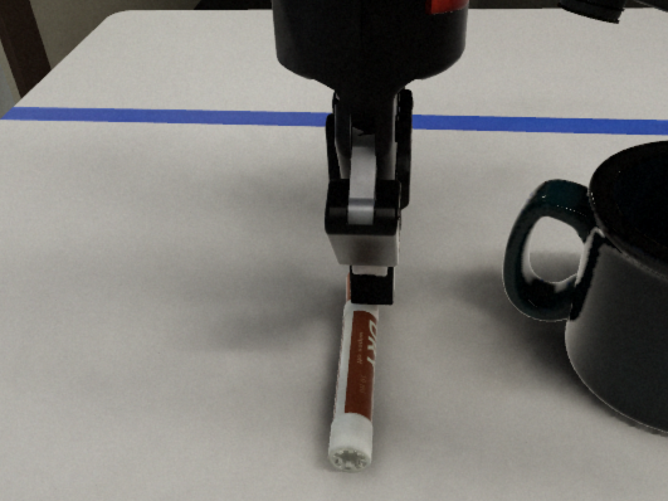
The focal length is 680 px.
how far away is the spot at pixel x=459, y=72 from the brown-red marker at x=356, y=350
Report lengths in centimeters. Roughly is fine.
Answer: In the real scene, the brown-red marker at x=356, y=350 and the spot at pixel x=459, y=72 are separated by 36 cm, point to point.
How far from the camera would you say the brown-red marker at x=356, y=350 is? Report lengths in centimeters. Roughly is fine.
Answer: The camera's distance to the brown-red marker at x=356, y=350 comes out to 32 cm.
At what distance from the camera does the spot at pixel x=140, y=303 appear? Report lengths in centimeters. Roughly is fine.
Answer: The z-distance from the camera to the spot at pixel x=140, y=303 is 38 cm.
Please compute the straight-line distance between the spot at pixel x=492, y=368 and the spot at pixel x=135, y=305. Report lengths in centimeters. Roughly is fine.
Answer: The spot at pixel x=135, y=305 lies at a distance from the spot at pixel x=492, y=368 of about 20 cm.
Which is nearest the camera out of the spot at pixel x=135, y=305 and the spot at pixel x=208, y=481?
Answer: Comparing the spot at pixel x=135, y=305 with the spot at pixel x=208, y=481, the nearer to the camera is the spot at pixel x=208, y=481.
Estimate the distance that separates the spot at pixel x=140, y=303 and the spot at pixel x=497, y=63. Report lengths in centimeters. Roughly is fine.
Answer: The distance separating the spot at pixel x=140, y=303 and the spot at pixel x=497, y=63 is roughly 40 cm.
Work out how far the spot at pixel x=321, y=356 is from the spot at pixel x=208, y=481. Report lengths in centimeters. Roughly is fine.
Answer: Going straight from the spot at pixel x=321, y=356 to the spot at pixel x=208, y=481 covers 8 cm.
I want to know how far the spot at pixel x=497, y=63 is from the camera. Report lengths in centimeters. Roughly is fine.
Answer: Seen from the camera, the spot at pixel x=497, y=63 lies at a depth of 61 cm.
